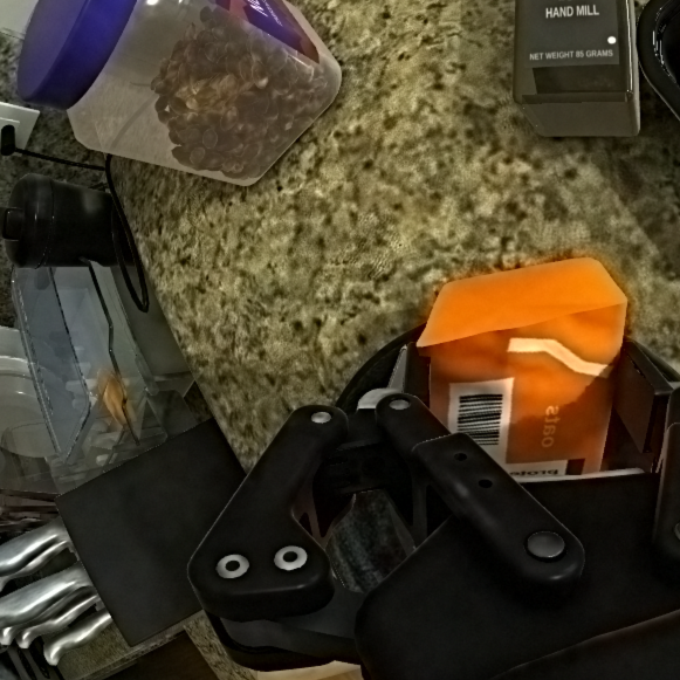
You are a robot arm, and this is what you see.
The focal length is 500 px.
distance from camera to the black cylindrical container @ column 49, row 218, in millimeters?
It's 406 millimeters away.

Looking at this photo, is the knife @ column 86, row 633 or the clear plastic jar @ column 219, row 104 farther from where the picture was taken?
It's the knife.

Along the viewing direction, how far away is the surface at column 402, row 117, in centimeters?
The depth is 26.4 centimeters.

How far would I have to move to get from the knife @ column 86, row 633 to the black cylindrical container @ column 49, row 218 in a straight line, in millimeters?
Just about 382 millimeters.

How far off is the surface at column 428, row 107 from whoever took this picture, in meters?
The depth is 0.254 meters.

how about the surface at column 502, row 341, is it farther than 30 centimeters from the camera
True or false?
false

